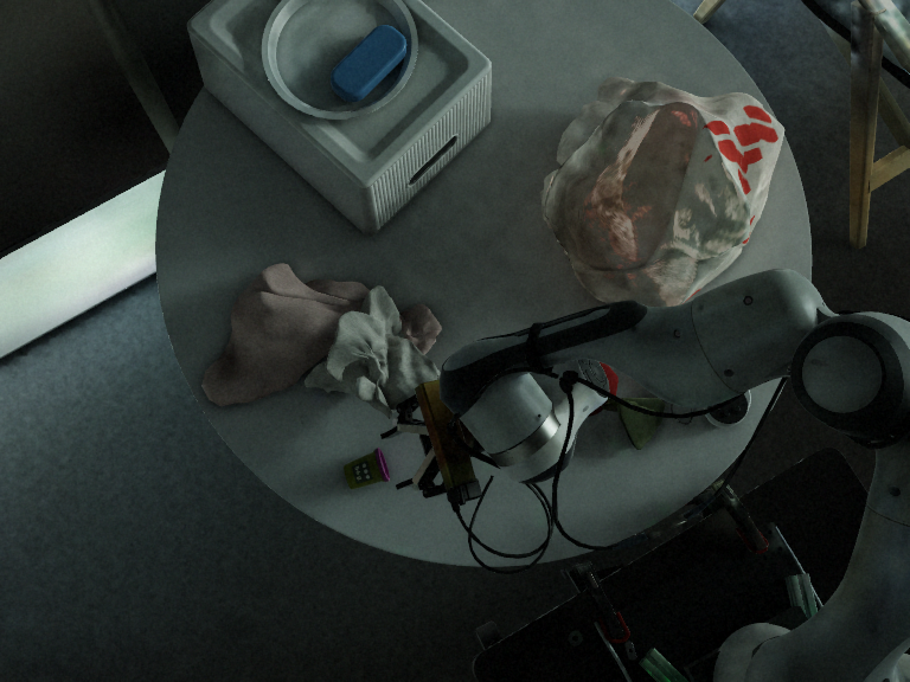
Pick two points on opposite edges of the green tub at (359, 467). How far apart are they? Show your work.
Real size ≈ 4.8 cm
Edge pixels: (345, 477), (377, 466)
Apparent size = √((377 - 345)² + (477 - 466)²) = 34 px
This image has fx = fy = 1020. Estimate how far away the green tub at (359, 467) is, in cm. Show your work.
Depth = focal length × real size / apparent size = 1020 × 4.8 / 34 = 144.0 cm
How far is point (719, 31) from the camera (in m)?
2.497
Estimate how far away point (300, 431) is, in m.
1.478
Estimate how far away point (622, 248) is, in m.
1.538
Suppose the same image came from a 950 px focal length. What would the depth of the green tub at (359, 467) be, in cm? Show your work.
Depth = focal length × real size / apparent size = 950 × 4.8 / 34 = 134.1 cm
